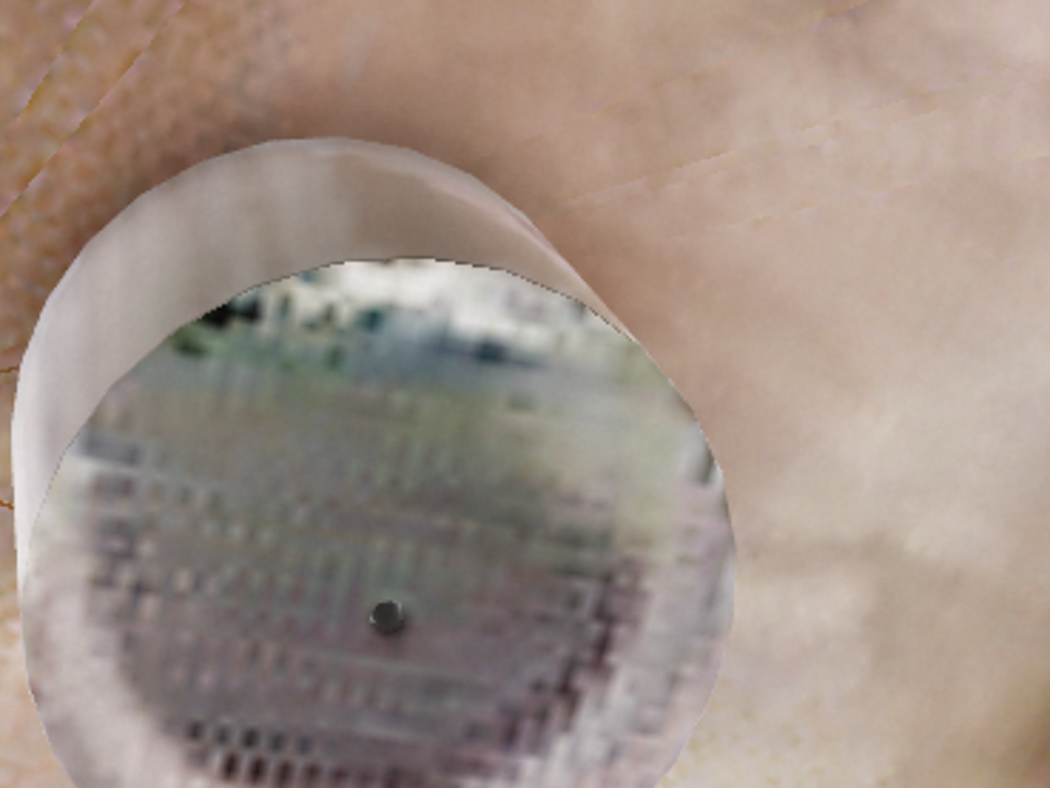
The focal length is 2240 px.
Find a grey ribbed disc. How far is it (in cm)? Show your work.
Pixel: (357, 550)
Edges: (74, 784), (606, 307)
Size in pixels = √((606 − 74)² + (784 − 307)²) = 715 px
Actual size ≈ 6.6 cm
Depth = focal length × actual size / size in pixels = 2240 × 6.6 / 715 = 20.7 cm
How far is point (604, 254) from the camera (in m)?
0.249
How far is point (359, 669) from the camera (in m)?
0.209
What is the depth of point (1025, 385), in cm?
26.4
